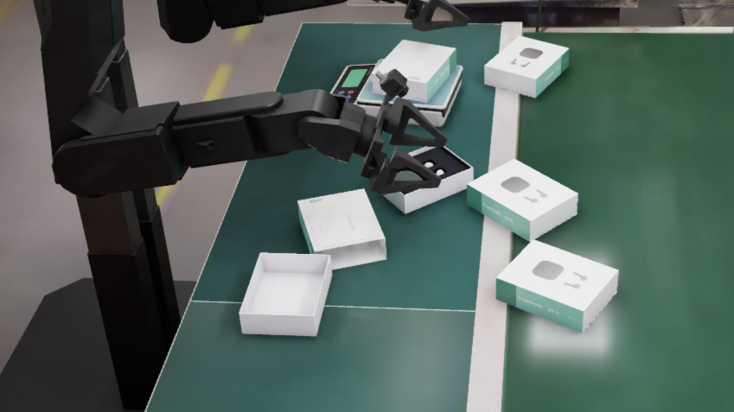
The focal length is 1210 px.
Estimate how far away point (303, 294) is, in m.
1.60
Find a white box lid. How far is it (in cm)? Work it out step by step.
Position in the image: (276, 306)
Edges: (245, 292), (326, 295)
Apparent size = sqrt((326 - 245)^2 + (295 - 292)^2) = 81 px
Real size ≈ 10.4 cm
Distance from the camera = focal length * real size / apparent size = 1210 * 10.4 / 81 = 155.4 cm
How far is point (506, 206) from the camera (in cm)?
169.3
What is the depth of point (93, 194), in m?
1.63
